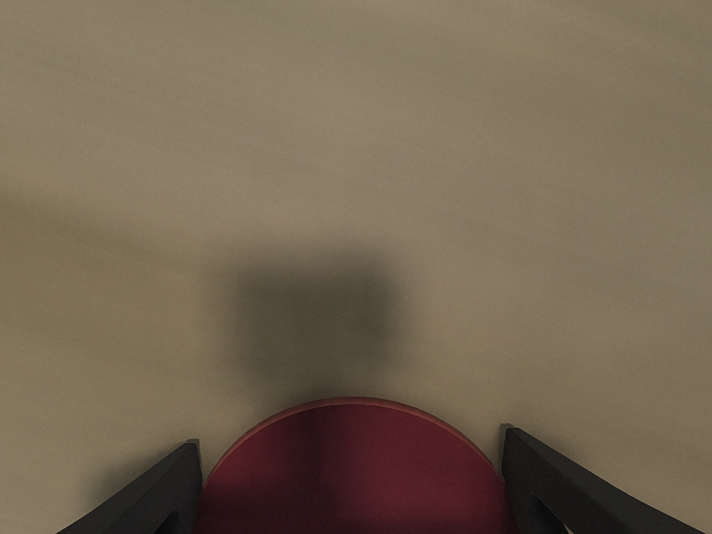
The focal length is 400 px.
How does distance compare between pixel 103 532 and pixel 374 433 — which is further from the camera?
pixel 374 433

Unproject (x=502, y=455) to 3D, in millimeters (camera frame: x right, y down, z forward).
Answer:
(38, 50, 105)

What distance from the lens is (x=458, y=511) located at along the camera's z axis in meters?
0.10

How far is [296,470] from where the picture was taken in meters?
0.10

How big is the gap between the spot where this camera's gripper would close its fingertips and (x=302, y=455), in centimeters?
1.2

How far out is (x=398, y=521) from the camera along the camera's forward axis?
0.10m

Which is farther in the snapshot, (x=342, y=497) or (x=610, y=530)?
(x=342, y=497)

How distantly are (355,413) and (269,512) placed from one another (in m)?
0.04

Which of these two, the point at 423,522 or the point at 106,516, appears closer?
the point at 106,516

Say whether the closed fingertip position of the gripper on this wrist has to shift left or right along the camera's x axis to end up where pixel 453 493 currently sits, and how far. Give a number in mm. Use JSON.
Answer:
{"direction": "right", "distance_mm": 27}

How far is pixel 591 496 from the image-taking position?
2.75 inches

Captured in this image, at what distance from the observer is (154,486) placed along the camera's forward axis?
7.9 cm

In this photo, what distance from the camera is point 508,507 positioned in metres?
0.10

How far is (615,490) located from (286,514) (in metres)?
0.07

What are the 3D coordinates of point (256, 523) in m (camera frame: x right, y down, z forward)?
(-0.026, 0.068, 0.103)

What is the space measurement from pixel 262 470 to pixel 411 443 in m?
0.04

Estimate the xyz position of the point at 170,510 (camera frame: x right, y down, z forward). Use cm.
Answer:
(-4.1, 5.4, 8.5)

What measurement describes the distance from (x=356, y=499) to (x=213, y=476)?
3.7 centimetres

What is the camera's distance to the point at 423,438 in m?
0.10

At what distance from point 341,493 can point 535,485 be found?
46 millimetres

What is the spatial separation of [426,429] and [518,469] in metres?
0.02

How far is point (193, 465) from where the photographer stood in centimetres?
9.8

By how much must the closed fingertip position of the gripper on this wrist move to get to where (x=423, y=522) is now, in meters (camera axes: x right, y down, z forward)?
(0.019, 0.017, 0.000)

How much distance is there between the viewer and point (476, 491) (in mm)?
104
